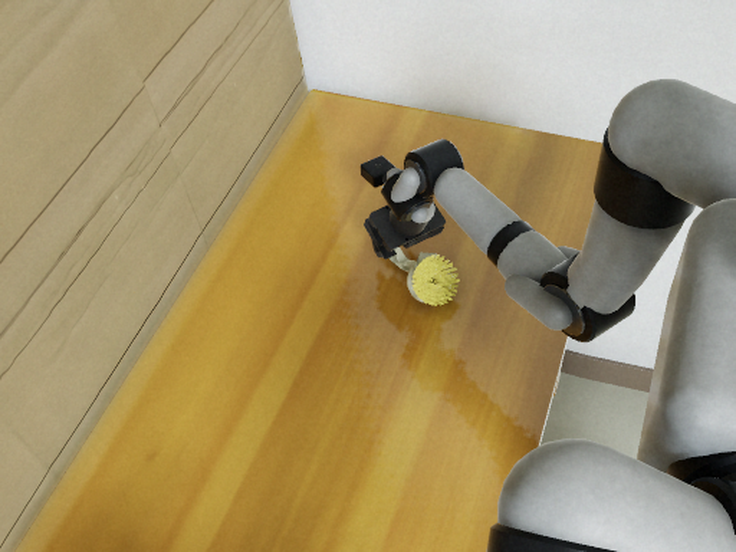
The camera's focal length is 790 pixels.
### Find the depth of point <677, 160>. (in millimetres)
604 mm

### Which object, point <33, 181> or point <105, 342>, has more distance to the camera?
point <105, 342>

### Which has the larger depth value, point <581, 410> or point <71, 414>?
point <581, 410>

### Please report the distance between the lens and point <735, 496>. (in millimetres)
412 mm

